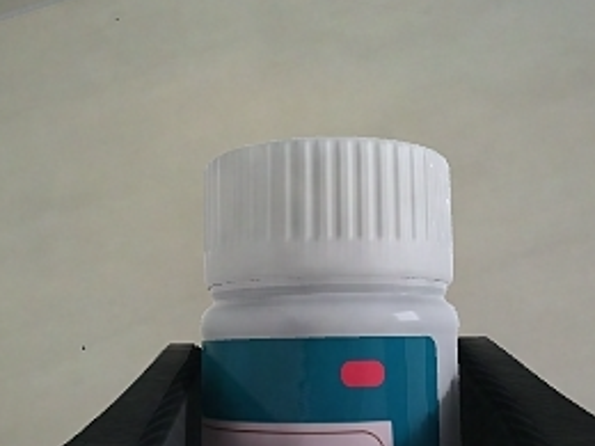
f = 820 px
Q: What's the camera depth reading for point x=8, y=314? Use mm.
A: Approximately 278 mm
Q: From where this photo was taken, how far away is point x=65, y=124? Use mm.
A: Approximately 290 mm
Q: If I'm looking through this camera, how far away is point x=307, y=291? Use mm.
A: Approximately 102 mm
Q: Please report the distance between the lens and point x=303, y=99. Use mm.
A: Approximately 290 mm
